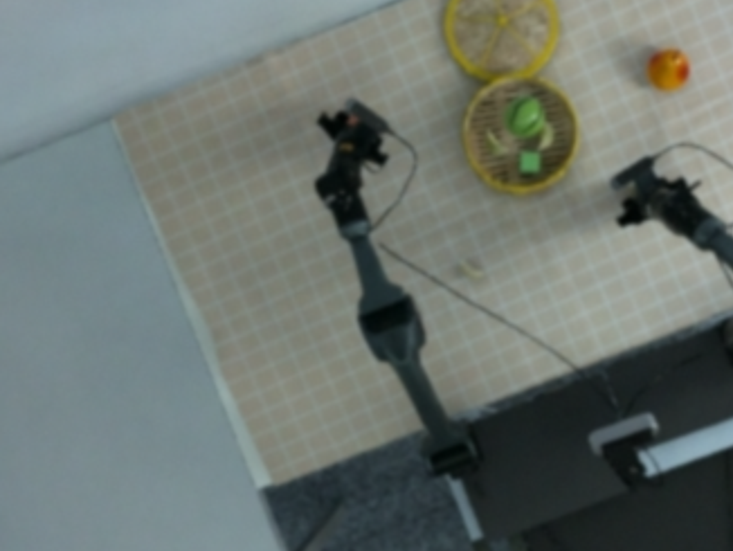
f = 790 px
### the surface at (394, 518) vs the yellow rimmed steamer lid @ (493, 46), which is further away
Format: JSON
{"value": "surface at (394, 518)"}

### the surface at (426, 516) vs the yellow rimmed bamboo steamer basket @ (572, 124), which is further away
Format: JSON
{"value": "surface at (426, 516)"}

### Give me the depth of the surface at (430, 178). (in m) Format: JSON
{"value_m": 1.57}

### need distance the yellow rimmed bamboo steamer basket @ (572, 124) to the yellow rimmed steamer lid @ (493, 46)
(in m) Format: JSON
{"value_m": 0.21}

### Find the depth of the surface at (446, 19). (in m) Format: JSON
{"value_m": 1.55}

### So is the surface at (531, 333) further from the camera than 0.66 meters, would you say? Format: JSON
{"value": true}

